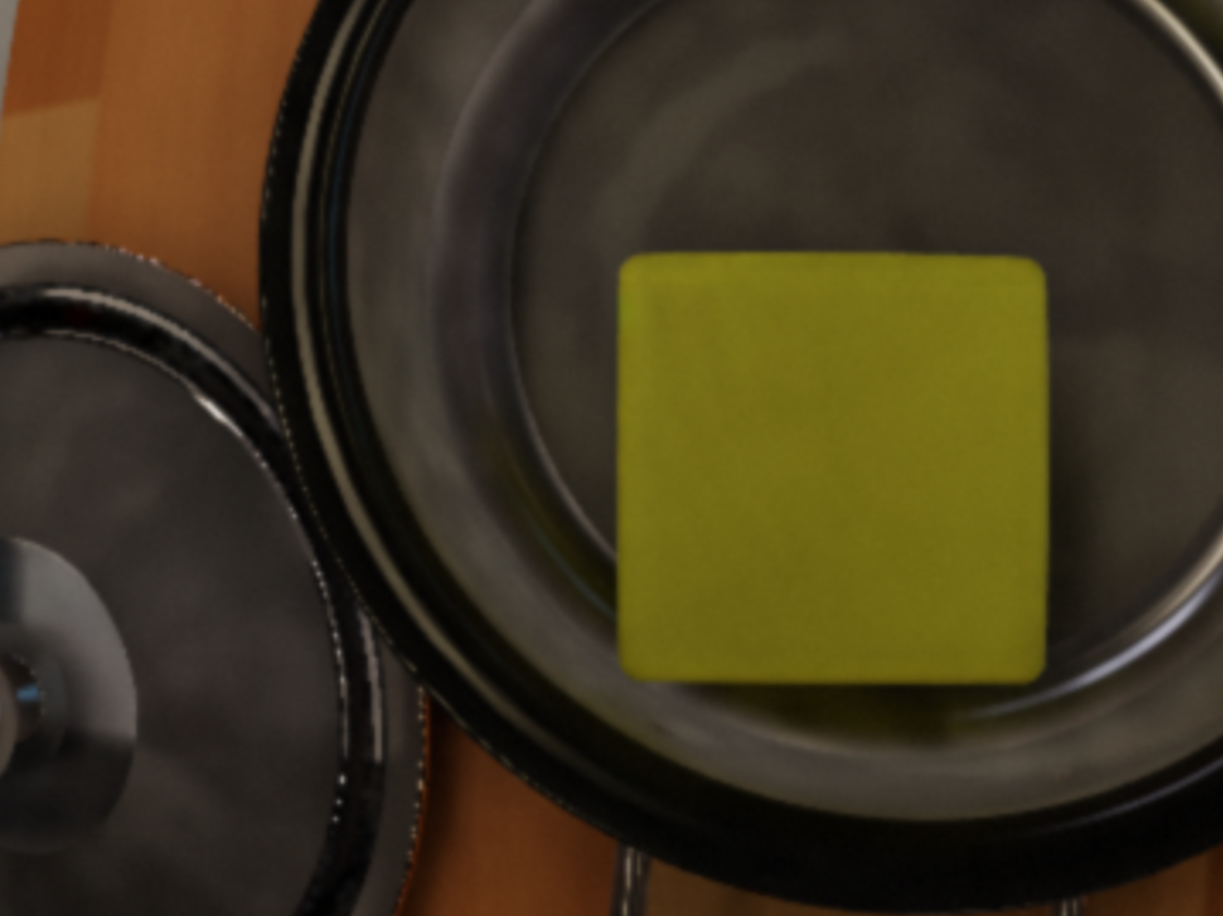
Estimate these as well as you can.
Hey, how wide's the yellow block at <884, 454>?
About 29 millimetres, judging by the image.
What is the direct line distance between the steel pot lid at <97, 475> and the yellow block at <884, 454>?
About 83 millimetres.
